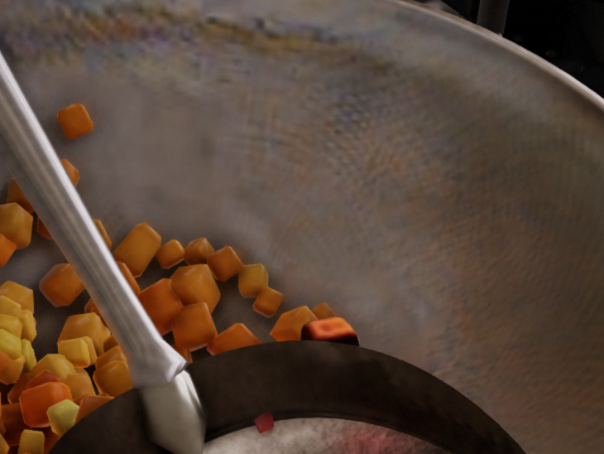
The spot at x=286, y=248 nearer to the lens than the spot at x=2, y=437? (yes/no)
no

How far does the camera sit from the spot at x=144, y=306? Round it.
approximately 0.40 meters

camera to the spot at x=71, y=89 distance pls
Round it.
approximately 0.41 meters

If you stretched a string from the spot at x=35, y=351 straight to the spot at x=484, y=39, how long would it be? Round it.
approximately 0.15 meters

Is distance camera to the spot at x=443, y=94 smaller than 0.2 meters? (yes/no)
no

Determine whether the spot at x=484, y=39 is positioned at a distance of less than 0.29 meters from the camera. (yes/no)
no

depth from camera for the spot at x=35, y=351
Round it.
approximately 0.40 meters

